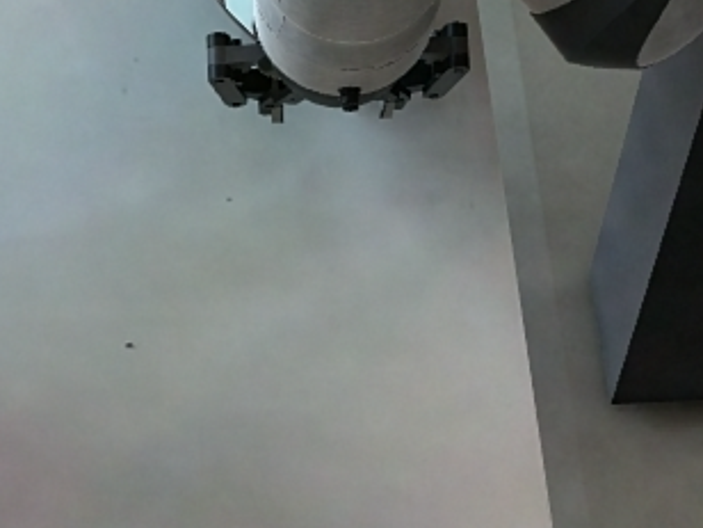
How far into the scene is the surface at column 204, row 204, counting from the camera? No need to be exact.
Roughly 1.3 metres
How far into the scene is the surface at column 633, row 382, counting from the camera? No need to be exact.
Roughly 2.0 metres
How far into the scene is the surface at column 74, row 145, counting from the camera? No need to be exact.
Roughly 1.3 metres
How far into the scene is the surface at column 544, row 181, counting from the camera? No need to be exact.
Roughly 2.2 metres
